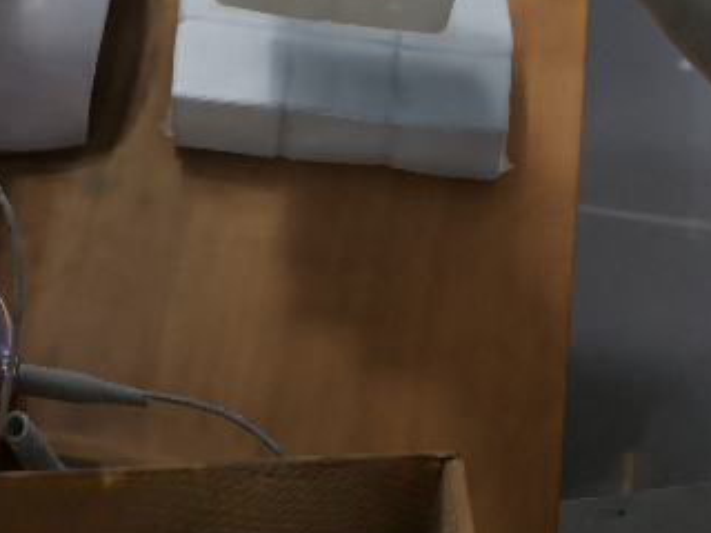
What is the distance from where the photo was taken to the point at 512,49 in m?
1.078

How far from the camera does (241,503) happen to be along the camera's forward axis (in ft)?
2.792

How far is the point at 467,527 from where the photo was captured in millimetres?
826

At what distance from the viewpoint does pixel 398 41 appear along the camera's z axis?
107.4 cm

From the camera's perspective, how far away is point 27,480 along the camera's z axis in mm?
820

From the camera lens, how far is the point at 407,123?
104.4 cm

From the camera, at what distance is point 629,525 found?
161.1 cm

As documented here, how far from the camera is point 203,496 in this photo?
84.4 centimetres

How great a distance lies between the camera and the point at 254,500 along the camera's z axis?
2.793ft
